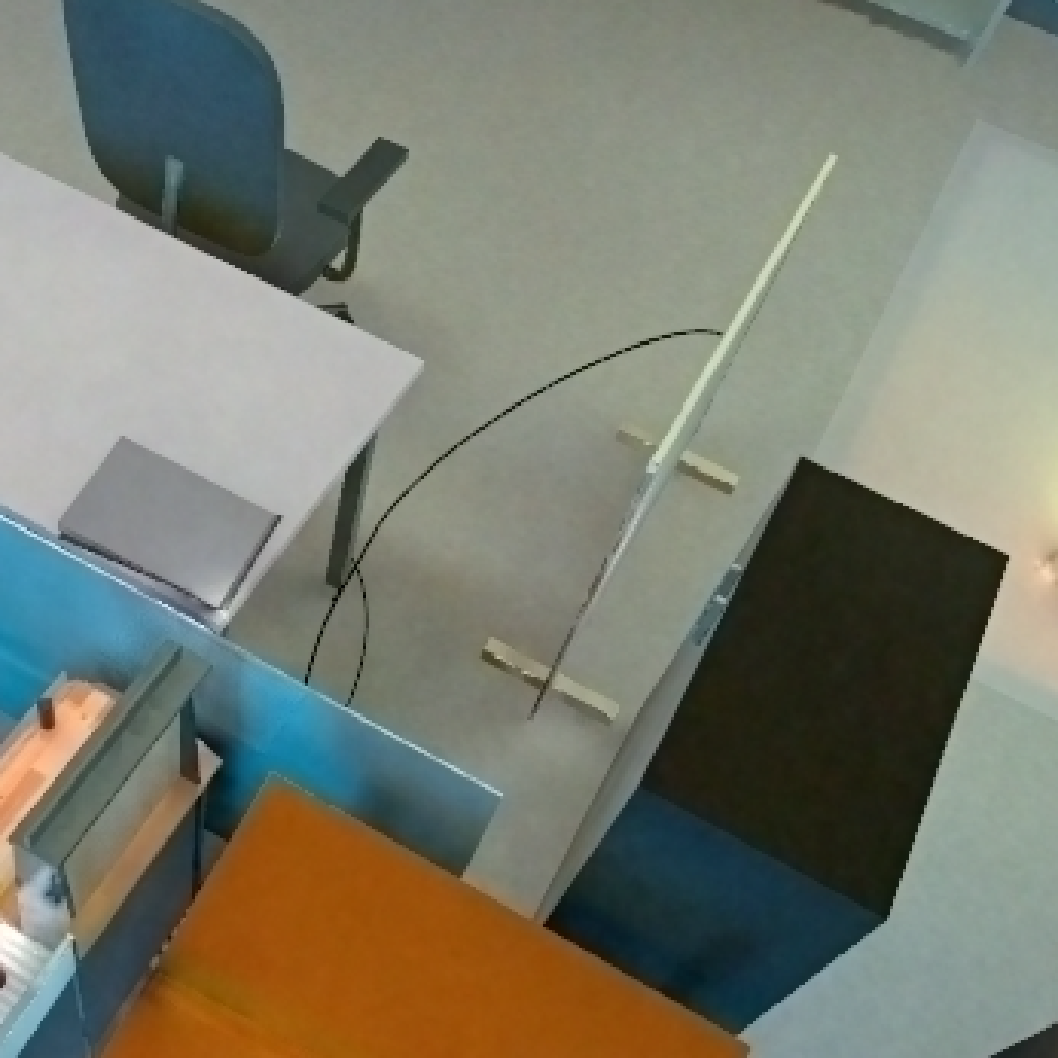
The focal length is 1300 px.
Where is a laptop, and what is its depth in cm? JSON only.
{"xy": [157, 535], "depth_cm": 209.2}
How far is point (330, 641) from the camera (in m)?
2.88
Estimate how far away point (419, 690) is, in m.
2.83
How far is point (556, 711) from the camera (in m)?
2.84
